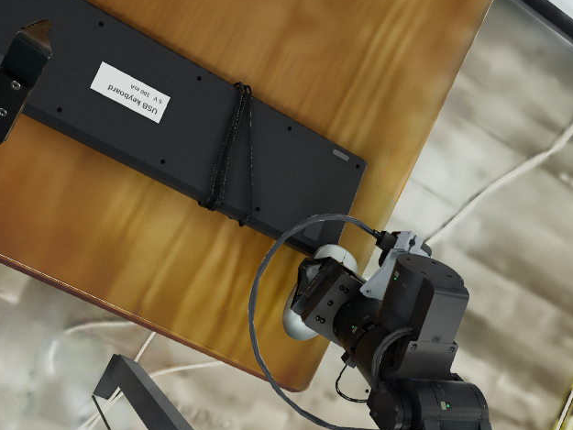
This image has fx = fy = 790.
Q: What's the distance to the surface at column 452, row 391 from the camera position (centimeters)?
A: ~63.5 centimetres
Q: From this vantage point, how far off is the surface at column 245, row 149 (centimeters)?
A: ~83.9 centimetres
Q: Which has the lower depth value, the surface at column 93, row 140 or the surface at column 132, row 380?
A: the surface at column 93, row 140
